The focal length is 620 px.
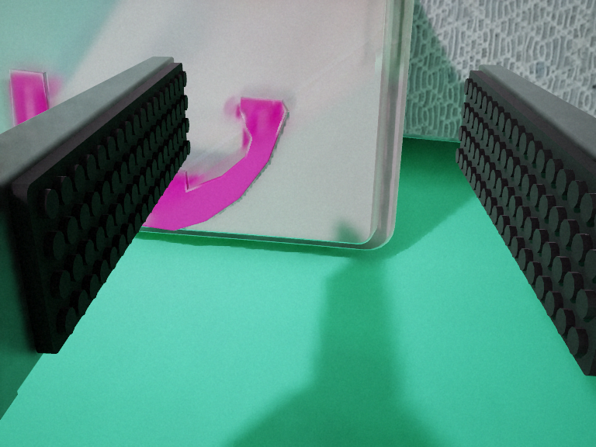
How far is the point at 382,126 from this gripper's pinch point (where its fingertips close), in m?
0.07

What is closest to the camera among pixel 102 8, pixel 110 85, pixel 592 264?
pixel 592 264

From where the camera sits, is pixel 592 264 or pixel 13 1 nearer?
pixel 592 264

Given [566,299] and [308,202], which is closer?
[566,299]

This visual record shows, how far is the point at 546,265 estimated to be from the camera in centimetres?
7.7

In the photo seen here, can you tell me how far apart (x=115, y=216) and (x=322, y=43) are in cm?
12.4

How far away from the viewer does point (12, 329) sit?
63 mm

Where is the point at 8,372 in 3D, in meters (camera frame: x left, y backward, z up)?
(0.029, -0.063, -0.015)

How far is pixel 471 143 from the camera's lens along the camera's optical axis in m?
0.12

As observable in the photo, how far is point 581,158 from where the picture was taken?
0.238 feet

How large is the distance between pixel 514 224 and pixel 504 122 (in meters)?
0.02

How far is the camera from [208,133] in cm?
20.9

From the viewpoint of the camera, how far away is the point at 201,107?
0.21 metres

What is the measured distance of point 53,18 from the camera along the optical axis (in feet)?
0.67

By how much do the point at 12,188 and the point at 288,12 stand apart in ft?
0.47

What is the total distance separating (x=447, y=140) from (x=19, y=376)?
0.852ft

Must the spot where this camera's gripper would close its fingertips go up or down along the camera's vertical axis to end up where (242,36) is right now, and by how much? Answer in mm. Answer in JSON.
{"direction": "up", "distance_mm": 35}

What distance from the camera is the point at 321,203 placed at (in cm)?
21.1

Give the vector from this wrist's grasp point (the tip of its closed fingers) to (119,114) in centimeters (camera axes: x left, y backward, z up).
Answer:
(3.1, 4.5, -0.9)

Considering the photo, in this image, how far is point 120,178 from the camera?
0.09 m

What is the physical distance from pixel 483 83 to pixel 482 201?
2.3 centimetres

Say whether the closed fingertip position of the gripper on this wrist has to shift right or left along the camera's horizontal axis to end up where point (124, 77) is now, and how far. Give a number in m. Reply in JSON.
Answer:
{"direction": "left", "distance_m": 0.035}

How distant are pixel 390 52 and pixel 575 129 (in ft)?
0.41

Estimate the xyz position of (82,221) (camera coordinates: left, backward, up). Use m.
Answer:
(0.025, -0.073, 0.000)

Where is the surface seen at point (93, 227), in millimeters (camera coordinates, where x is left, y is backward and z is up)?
(26, -79, -1)

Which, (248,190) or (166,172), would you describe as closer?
(166,172)

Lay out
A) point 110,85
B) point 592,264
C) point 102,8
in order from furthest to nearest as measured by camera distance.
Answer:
point 102,8
point 110,85
point 592,264
